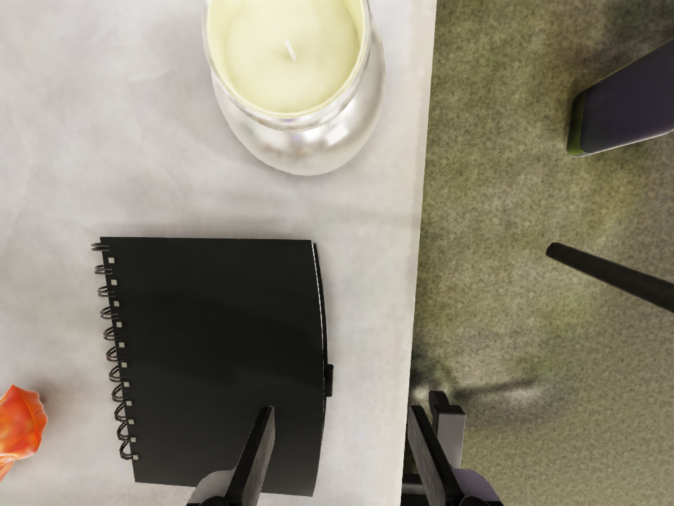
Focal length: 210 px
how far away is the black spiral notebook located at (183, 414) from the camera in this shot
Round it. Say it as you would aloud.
fourteen centimetres
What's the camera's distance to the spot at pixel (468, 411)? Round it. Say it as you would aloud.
sixty-four centimetres
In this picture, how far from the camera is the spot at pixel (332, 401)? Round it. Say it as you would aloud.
sixteen centimetres
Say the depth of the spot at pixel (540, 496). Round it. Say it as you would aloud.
sixty-seven centimetres
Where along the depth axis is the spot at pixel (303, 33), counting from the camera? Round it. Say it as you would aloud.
nine centimetres
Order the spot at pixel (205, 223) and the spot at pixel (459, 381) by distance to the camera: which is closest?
the spot at pixel (205, 223)
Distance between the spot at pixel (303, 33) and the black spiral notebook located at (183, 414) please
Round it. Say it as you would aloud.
twenty-three centimetres
